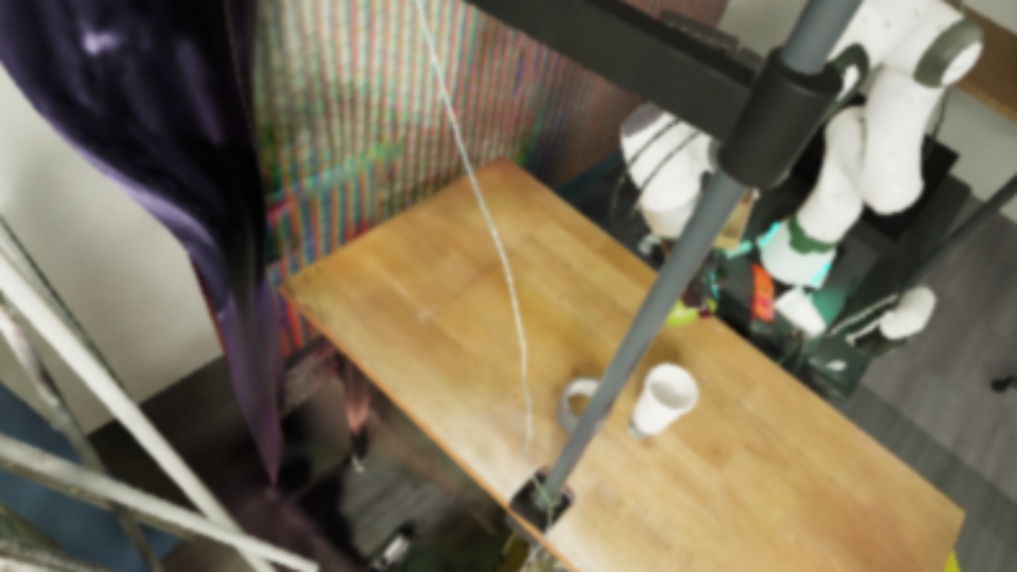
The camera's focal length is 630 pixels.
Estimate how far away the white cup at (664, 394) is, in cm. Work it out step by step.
Physical size ≈ 13.0 cm
Opposite edges: (635, 424), (686, 373)
Apparent size = √((686 - 635)² + (424 - 373)²) = 72 px
Distance from the camera = focal length × physical size / apparent size = 630 × 13.0 / 72 = 113.8 cm
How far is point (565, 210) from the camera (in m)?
1.408
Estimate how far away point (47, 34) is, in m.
0.779
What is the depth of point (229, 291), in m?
1.131
